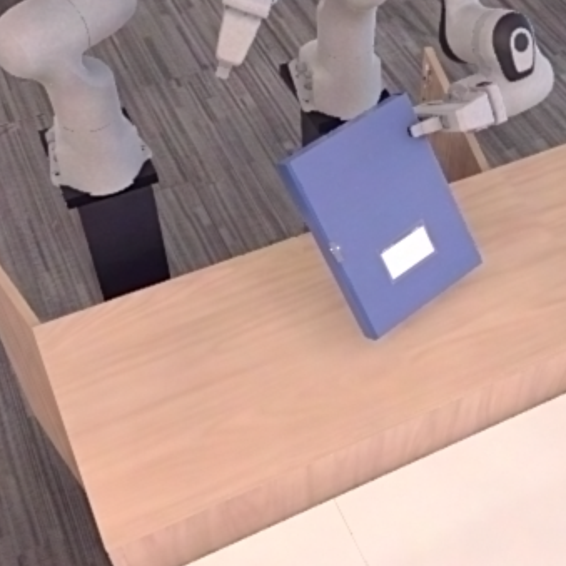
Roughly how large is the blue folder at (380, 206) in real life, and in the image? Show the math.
True size ≈ 31.9 cm
Opposite edges: (340, 127), (429, 301)
Size in the image = √((429 − 340)² + (301 − 127)²) = 195 px
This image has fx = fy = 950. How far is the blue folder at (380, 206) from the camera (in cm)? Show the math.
Depth = focal length × true size / size in the image = 950 × 31.9 / 195 = 155.4 cm
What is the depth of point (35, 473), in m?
2.343
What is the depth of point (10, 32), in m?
1.439
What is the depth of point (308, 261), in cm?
168.7
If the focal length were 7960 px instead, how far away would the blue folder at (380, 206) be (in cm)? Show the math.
Depth = focal length × true size / size in the image = 7960 × 31.9 / 195 = 1302.2 cm
